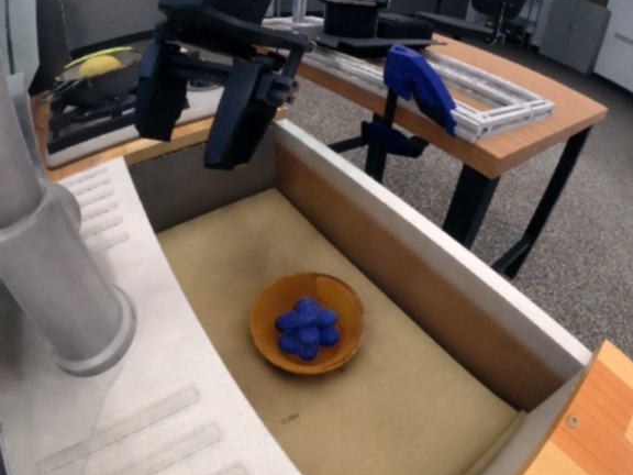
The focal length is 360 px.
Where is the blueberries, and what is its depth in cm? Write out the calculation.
Pixel: (295, 339)
Opposite edges: (281, 351), (331, 310)
Span in pixels = √((331 - 281)² + (351 - 310)²) = 65 px
Real span ≈ 4.5 cm
Distance from the camera = focal length × real span / span in pixels = 360 × 4.5 / 65 = 24.9 cm
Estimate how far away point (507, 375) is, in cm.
21.3
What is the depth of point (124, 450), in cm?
9.9
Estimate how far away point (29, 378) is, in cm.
10.6
